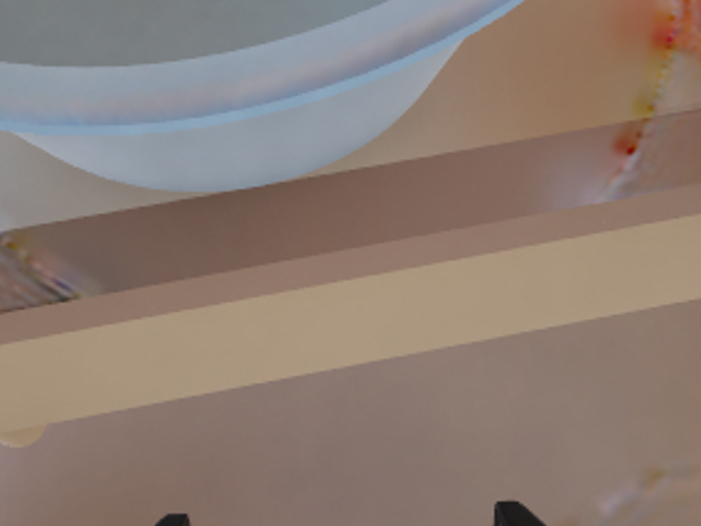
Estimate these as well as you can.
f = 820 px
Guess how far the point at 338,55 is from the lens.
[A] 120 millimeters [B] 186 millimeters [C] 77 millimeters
[B]
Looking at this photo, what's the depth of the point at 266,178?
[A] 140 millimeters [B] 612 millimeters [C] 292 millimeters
[C]
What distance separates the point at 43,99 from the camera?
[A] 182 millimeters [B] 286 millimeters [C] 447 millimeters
[A]
